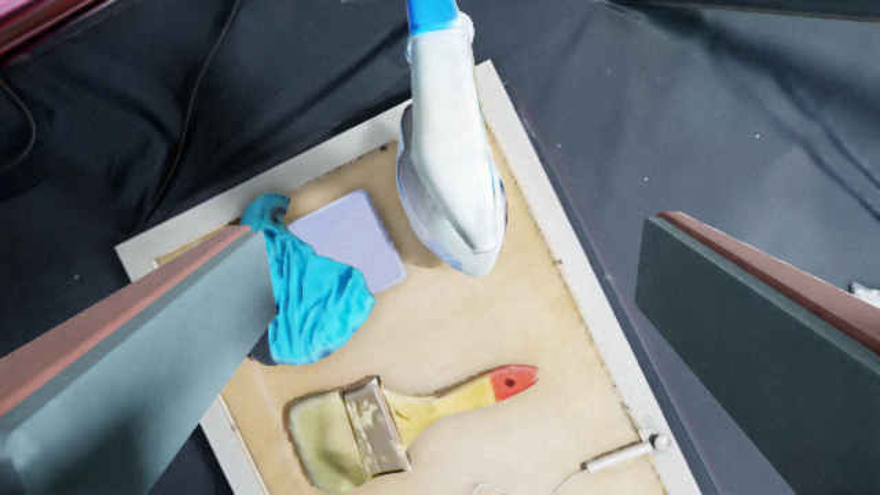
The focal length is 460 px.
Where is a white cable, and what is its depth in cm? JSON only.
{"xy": [645, 447], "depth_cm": 32.0}
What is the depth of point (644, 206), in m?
0.37
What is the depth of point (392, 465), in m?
0.32
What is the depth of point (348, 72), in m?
0.37
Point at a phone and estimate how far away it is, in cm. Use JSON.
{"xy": [334, 227], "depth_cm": 32.5}
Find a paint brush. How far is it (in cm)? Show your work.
Pixel: (370, 444)
Opposite edges: (299, 453), (540, 374)
Apparent size = √((540 - 299)² + (453 - 374)²) = 254 px
Actual size ≈ 17.5 cm
Distance from the camera = focal length × actual size / apparent size = 460 × 17.5 / 254 = 31.7 cm
